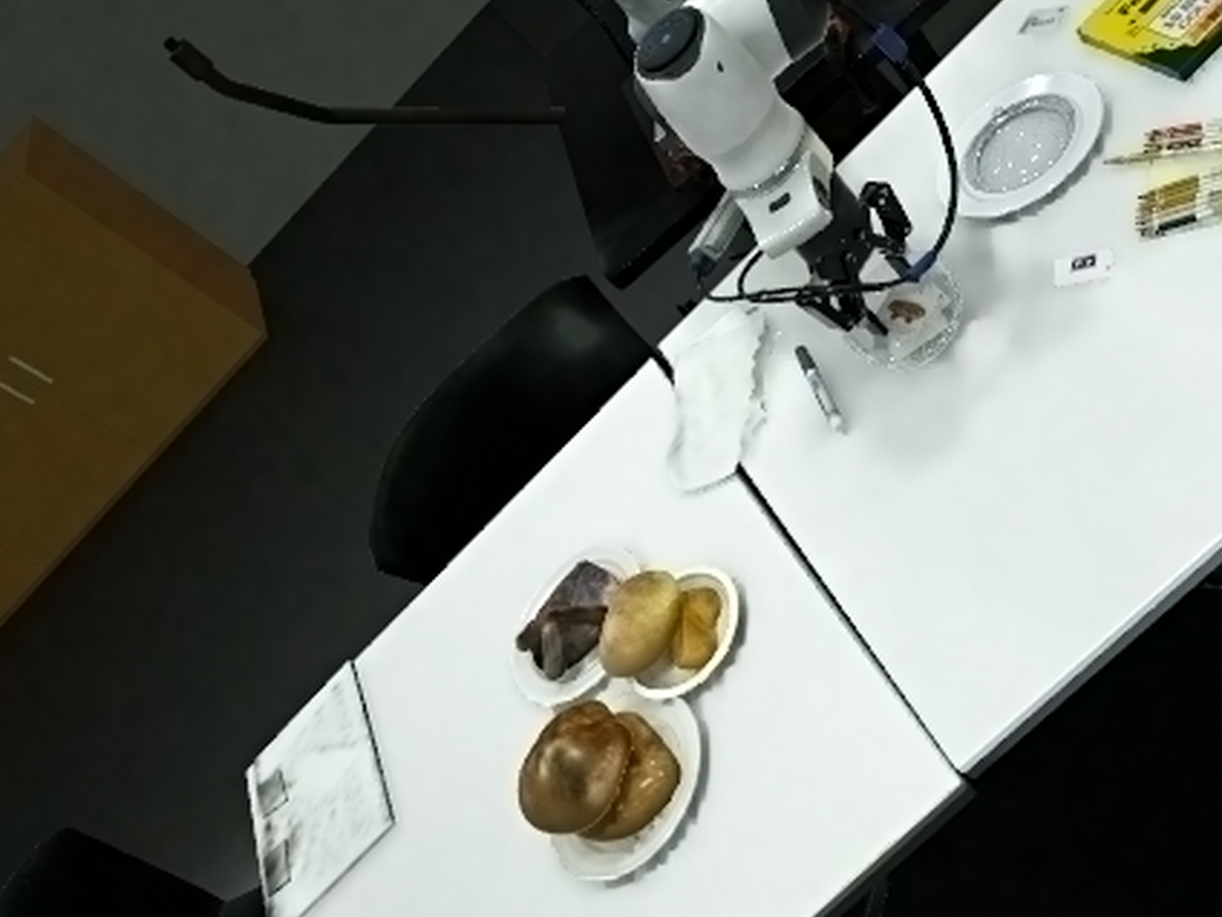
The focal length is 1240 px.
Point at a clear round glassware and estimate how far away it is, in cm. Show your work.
Position in the image: (1027, 125)
Edge pixels: (965, 162), (1074, 126)
Apparent size = sqrt((1074 - 965)^2 + (162 - 126)^2) = 115 px
True size: about 12.1 cm
Distance = focal length * true size / apparent size = 1240 * 12.1 / 115 = 130.5 cm
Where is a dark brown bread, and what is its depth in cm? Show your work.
Position in the image: (563, 644)
Edge pixels: (537, 665), (611, 573)
Apparent size = sqrt((611 - 537)^2 + (665 - 573)^2) = 118 px
True size: about 12.6 cm
Distance = focal length * true size / apparent size = 1240 * 12.6 / 118 = 132.4 cm
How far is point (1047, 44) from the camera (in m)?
1.355
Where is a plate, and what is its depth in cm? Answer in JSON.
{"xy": [678, 725], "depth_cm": 116.9}
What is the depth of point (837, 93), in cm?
158.0
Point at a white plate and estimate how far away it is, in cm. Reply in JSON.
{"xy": [1015, 200], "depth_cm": 124.6}
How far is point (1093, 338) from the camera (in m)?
1.108
